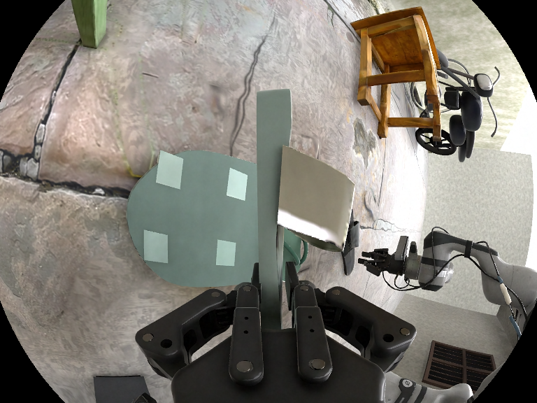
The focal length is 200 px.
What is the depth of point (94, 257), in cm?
23.4
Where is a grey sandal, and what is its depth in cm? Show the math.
Pixel: (290, 178)
Endpoints: (257, 209), (351, 207)
Span in pixels = sqrt((351 - 257)^2 + (209 - 207)^2) = 94 px
True span ≈ 6.2 cm
Distance from the camera = focal length * true span / span in pixels = 200 * 6.2 / 94 = 13.2 cm
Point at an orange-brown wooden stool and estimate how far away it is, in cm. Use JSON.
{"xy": [399, 34], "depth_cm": 61.8}
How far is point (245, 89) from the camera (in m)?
0.393
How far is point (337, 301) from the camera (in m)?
0.095
